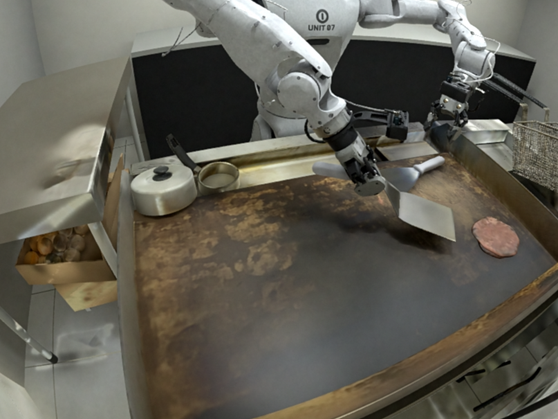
- the wire fryer basket at (x=486, y=82) depth value: 86.6 cm.
- the white handled metal spatula at (x=407, y=208) → the wire fryer basket at (x=486, y=82) length: 64.8 cm.
- sensor-to-lidded pot at (x=154, y=184) distance: 67.0 cm.
- farther from camera (the black handled saucepan at (x=179, y=151) vs the larger pink raw burger patty at (x=488, y=232)): The black handled saucepan.
- further back: the spot at pixel (x=110, y=237) or the spot at pixel (x=503, y=229): The spot at pixel (x=110, y=237).
- the white handled metal spatula at (x=407, y=208) depth (from camera): 63.0 cm.
- sensor-to-spot at pixel (x=256, y=32) distance: 45.3 cm.
